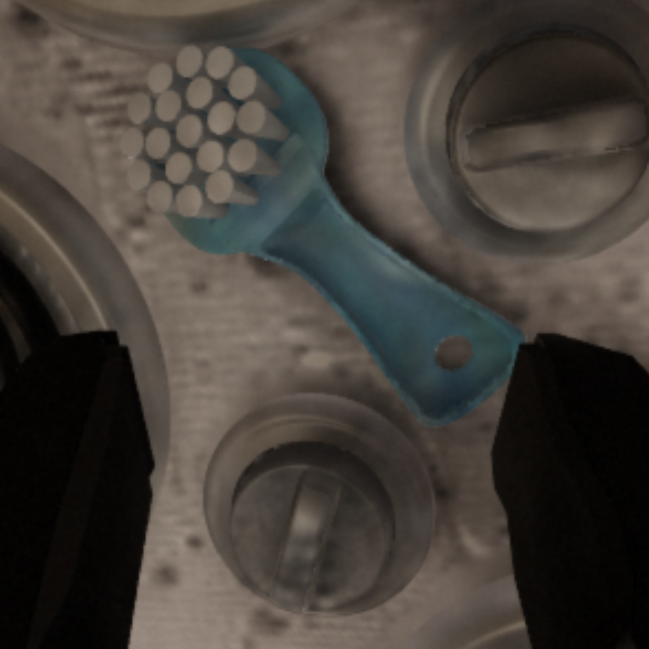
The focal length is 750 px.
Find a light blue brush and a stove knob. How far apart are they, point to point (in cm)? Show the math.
Light blue brush: pixel (217, 171), depth ≈ 13.3 cm
Stove knob: pixel (533, 153), depth ≈ 12.8 cm
Difference in the image plane ≈ 5.4 cm
Depth difference = 13.3 − 12.8 = 0.5 cm
Total distance = √(difference in the image plane² + depth difference²) = √(5.4² + 0.5²) = 5.4 cm
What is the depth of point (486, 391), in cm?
15.3
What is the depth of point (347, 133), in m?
0.15
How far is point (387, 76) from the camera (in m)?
0.15
